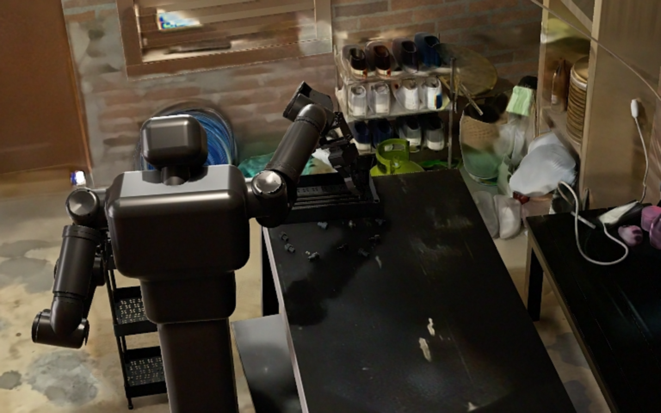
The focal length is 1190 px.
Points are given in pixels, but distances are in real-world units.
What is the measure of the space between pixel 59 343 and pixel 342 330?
0.736 metres

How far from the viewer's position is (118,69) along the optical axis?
4.791 m

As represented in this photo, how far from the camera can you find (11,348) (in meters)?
4.255

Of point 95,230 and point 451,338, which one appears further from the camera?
point 451,338

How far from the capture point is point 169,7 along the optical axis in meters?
4.685

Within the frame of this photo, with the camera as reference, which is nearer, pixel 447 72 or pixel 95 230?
pixel 95 230

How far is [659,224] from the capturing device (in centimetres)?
386.0

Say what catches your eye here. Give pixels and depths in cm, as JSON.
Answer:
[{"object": "black tiered tray rack", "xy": [147, 326], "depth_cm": 379.3}, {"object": "tall basket", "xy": [478, 131], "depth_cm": 482.1}, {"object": "black open tray", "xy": [355, 209], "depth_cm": 355.4}, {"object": "white cloth", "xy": [551, 167], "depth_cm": 458.8}]

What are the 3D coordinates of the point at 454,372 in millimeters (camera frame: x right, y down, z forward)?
(315, 419, 3013)

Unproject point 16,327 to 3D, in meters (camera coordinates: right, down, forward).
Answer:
(-1.146, 0.442, 4.352)

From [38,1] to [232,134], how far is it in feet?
3.100

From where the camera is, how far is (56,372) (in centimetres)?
414.6

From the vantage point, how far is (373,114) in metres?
4.795

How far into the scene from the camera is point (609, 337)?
3.555 metres

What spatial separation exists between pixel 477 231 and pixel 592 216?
71.9 centimetres

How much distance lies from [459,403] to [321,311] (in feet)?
1.606

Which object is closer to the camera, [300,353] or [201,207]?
[201,207]

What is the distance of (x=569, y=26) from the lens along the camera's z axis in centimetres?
453.6
